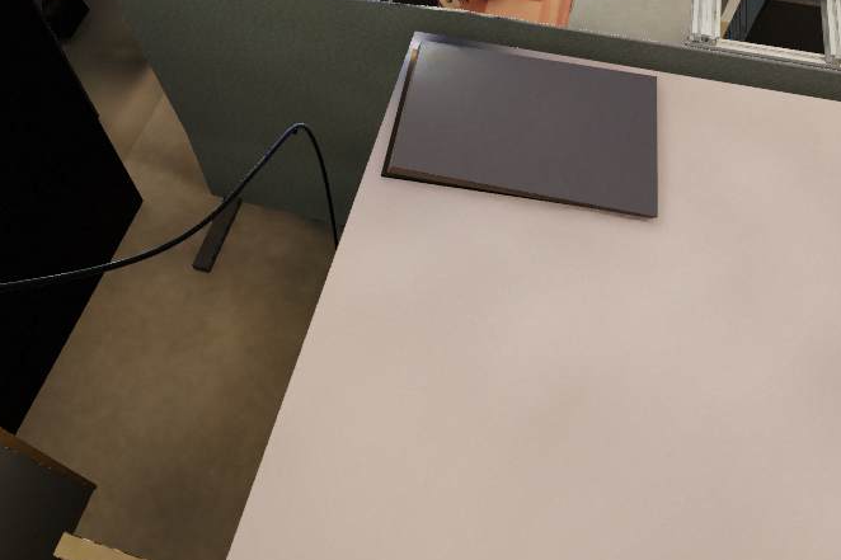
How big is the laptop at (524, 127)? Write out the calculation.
True size: about 31.0 cm
Edges: (397, 107), (657, 148)
Apparent size = sqrt((657 - 397)^2 + (148 - 107)^2) = 263 px
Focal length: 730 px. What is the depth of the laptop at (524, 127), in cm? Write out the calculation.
Depth = focal length * true size / apparent size = 730 * 31.0 / 263 = 86.0 cm
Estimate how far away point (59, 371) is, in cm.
148.4
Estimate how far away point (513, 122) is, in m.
0.88
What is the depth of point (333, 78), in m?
1.19
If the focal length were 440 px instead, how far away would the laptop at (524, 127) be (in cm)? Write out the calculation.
Depth = focal length * true size / apparent size = 440 * 31.0 / 263 = 51.9 cm
